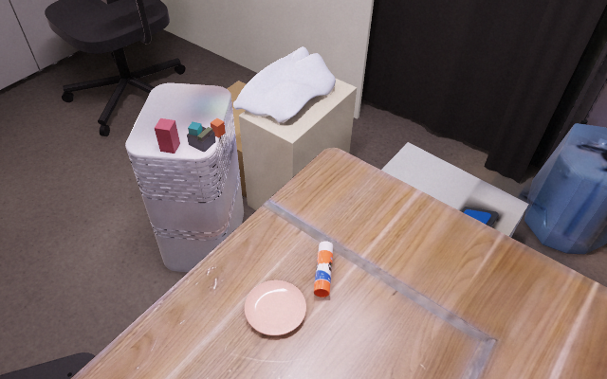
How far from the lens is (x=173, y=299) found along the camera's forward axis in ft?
2.68

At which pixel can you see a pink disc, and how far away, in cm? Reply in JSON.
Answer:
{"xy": [289, 303], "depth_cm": 81.4}

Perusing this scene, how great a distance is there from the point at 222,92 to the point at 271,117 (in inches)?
7.75

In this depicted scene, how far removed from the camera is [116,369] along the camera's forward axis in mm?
737

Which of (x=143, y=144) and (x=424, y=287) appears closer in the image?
(x=424, y=287)

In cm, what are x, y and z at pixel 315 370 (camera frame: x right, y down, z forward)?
(1.8, 27.0, 74.1)

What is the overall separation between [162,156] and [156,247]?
24.70 inches

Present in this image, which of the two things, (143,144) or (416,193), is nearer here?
(416,193)

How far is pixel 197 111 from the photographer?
1582 mm

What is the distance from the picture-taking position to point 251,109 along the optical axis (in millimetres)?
1732

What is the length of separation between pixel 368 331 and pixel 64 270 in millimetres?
1480

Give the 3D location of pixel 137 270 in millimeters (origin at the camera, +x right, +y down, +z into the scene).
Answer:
(-627, 305, 1878)

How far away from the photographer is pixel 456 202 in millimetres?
1807

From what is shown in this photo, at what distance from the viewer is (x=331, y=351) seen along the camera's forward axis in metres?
0.76

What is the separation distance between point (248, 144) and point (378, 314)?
1131mm

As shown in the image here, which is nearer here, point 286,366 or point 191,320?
point 286,366

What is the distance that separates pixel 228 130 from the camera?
1639 mm

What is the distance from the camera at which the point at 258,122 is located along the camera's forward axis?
1.73 m
